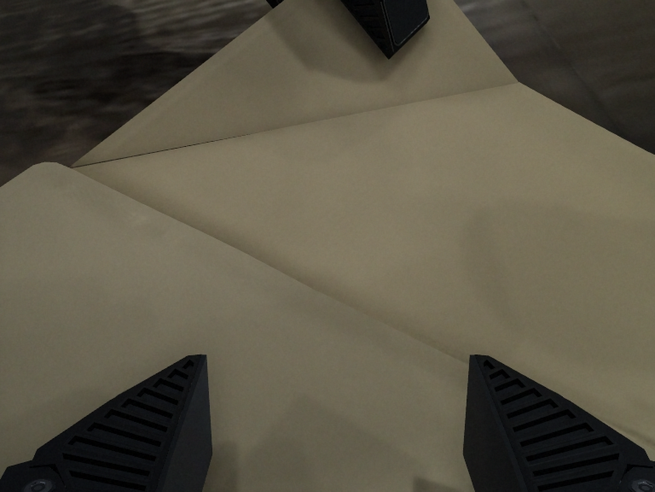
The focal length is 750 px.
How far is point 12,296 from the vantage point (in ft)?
0.674

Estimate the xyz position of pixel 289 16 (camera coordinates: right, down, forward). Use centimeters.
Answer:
(-1.4, -8.7, 28.4)

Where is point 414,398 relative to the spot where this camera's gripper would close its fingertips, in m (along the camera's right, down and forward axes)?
(0.021, 0.005, 0.020)

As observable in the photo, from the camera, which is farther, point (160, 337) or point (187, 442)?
point (160, 337)

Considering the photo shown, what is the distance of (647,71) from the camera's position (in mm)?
338

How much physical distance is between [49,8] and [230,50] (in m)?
0.143

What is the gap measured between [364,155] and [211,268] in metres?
0.081

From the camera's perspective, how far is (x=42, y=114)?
32.2 cm

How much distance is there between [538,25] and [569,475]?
0.274 meters

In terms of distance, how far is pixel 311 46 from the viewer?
0.937 ft

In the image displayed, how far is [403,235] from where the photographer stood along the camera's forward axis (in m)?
0.251

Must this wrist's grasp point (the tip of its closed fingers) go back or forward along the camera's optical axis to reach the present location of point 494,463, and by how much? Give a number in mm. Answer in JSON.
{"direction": "back", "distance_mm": 33}

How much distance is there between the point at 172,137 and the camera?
261 millimetres

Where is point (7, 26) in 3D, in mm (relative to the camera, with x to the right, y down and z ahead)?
(-152, -105, 358)

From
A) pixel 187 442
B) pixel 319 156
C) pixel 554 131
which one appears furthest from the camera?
pixel 554 131

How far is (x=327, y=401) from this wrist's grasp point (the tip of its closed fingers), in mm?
17

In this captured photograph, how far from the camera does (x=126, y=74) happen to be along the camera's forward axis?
0.337 metres

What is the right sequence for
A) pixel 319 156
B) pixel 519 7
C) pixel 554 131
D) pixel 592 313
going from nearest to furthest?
pixel 592 313 < pixel 319 156 < pixel 554 131 < pixel 519 7

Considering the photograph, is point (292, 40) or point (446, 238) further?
point (292, 40)

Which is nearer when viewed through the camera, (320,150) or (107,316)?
(107,316)

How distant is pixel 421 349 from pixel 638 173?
132 millimetres

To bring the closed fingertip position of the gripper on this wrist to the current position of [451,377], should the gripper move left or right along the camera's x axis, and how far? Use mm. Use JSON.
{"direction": "right", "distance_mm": 32}

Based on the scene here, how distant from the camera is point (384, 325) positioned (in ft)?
0.721

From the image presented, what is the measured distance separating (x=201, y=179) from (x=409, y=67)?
0.331 feet

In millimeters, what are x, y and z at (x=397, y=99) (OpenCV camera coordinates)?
(28, -57, 296)

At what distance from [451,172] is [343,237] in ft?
0.180

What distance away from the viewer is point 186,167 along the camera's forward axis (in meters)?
0.255
